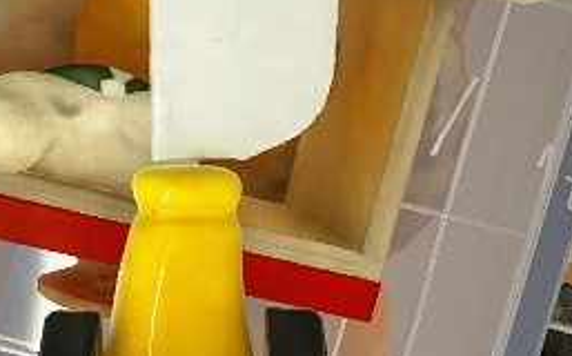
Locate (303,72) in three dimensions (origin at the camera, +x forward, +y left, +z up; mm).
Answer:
(144, -2, 14)

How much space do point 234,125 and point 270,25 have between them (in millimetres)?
14

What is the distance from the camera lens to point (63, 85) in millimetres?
195

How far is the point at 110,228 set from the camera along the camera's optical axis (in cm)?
21.2

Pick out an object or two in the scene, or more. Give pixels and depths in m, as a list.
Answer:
- knife (268, 85): 0.142 m

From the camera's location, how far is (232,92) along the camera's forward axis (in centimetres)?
14.1

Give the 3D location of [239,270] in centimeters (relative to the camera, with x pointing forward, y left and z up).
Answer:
(13.8, 0.6, -1.2)

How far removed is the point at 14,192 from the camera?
0.21 meters

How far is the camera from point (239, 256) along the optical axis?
0.452 feet

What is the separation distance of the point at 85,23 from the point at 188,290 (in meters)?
0.13

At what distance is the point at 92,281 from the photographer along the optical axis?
0.25m

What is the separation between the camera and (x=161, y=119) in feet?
0.45

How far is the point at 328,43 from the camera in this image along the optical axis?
144 millimetres
